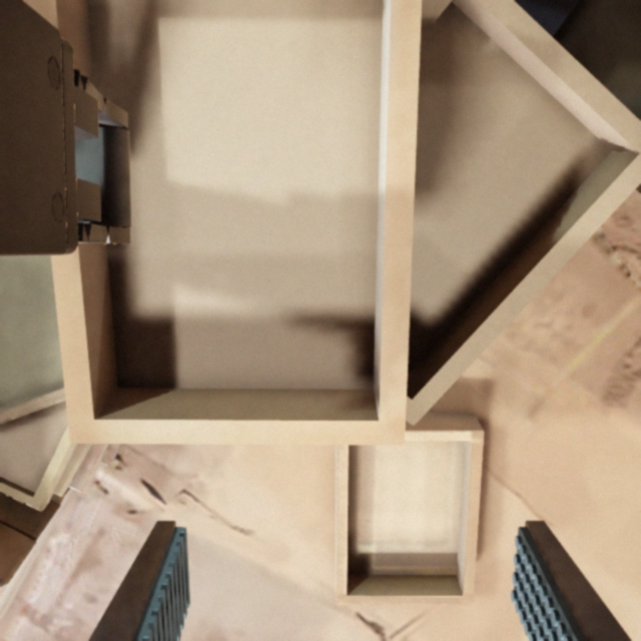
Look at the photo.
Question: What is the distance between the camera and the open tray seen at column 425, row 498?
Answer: Approximately 67.8 cm

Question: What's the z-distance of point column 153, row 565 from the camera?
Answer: Approximately 16.2 cm

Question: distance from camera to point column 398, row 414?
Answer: Approximately 27.3 cm

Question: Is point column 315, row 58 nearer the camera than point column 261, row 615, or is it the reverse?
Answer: Point column 315, row 58

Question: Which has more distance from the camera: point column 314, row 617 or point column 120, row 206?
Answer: Point column 314, row 617

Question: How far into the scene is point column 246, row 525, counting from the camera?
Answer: Approximately 69.4 cm

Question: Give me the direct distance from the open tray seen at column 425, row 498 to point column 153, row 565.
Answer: Approximately 54.5 cm

